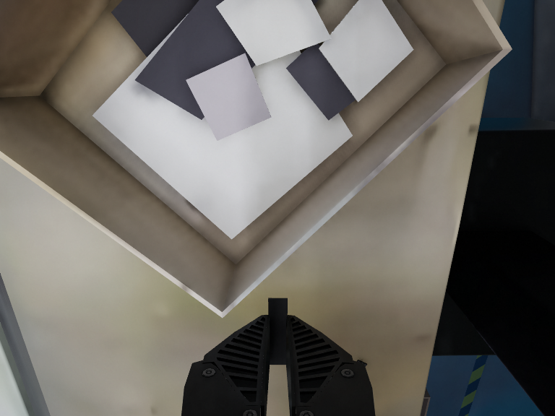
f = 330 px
Give the depth of the spot at column 504, row 232 relative to the camera. Reply in plain English. About 715 mm.
How far from the camera would you say the pale grey square card located at column 219, row 100 is? Reply in plain English. Maybe 201 mm.
What depth does the camera see the spot at column 338, row 8 at? Reply in plain English. Around 198 mm.
